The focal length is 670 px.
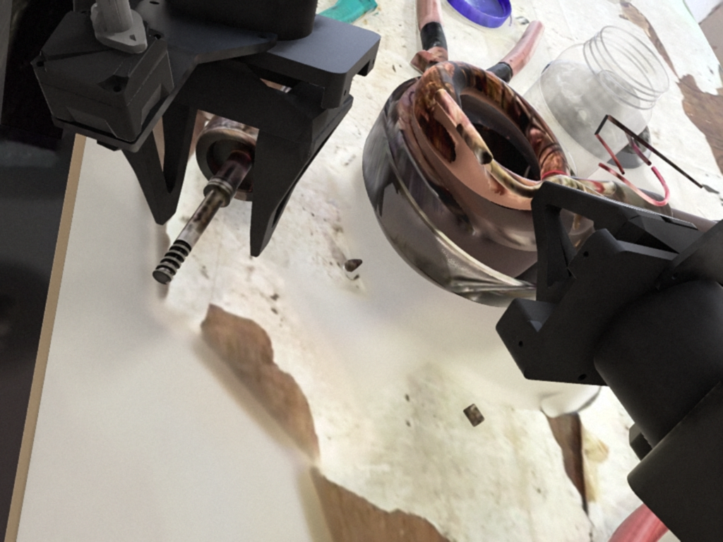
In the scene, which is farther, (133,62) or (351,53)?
(351,53)

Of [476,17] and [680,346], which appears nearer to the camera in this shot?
[680,346]

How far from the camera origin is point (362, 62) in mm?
250

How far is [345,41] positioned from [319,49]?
20 mm

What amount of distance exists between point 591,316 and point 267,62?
14.7cm

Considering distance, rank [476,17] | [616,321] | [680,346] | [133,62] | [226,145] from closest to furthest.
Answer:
[133,62] → [680,346] → [616,321] → [226,145] → [476,17]

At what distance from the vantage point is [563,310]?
9.53 inches

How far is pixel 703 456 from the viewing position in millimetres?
202

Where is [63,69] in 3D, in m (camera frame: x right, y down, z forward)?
(-0.073, -0.049, 0.164)

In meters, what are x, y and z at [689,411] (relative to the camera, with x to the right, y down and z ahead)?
(0.107, 0.046, 0.217)

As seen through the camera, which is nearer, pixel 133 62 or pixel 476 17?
pixel 133 62

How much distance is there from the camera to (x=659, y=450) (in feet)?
0.713

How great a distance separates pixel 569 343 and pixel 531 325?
0.015 meters

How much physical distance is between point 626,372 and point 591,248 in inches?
1.88

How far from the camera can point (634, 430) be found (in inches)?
10.14

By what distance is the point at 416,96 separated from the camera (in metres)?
0.360

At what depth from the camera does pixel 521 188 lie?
1.111ft

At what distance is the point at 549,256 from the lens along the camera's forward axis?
0.310 m

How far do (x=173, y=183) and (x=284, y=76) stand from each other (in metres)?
0.073

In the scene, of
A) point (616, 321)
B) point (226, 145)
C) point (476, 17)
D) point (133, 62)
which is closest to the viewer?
point (133, 62)

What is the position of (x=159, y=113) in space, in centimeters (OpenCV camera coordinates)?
(-5.7, -4.5, 18.8)

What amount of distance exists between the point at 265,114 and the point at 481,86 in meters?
0.195

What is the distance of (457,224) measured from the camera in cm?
34.7
